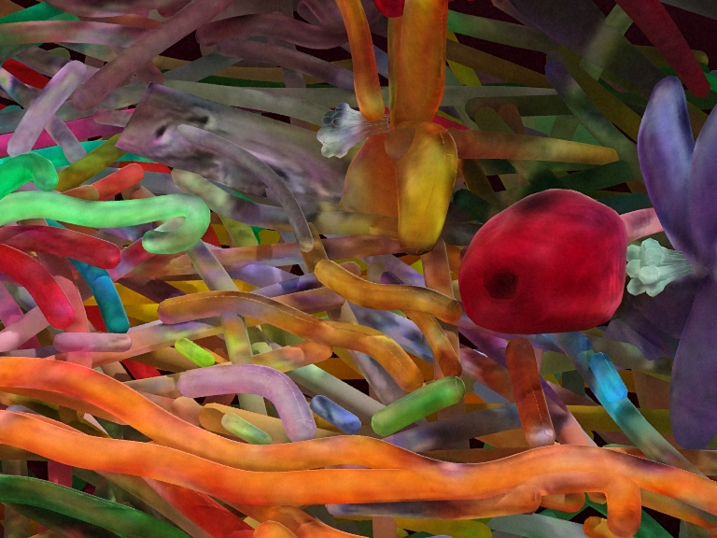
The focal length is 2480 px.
In camera coordinates, the red bud seen at column 560, row 280 has a depth of 0.505 m.
The image puts the surface at column 542, row 430 at a depth of 0.509 m.
The distance between the lens and the yellow orange flower seen at column 410, row 181 is 0.565 m.
Of the surface at column 192, row 98 and the surface at column 320, row 406, the more distant from the viewpoint is the surface at column 192, row 98.
In this image, the depth of the surface at column 647, row 227 is roughly 0.558 m.
The distance from the surface at column 286, row 525 to the surface at column 698, row 253 is 0.118 m.
The segment joining the yellow orange flower seen at column 410, row 181 and the red bud seen at column 560, row 280 has a length of 0.070 m.
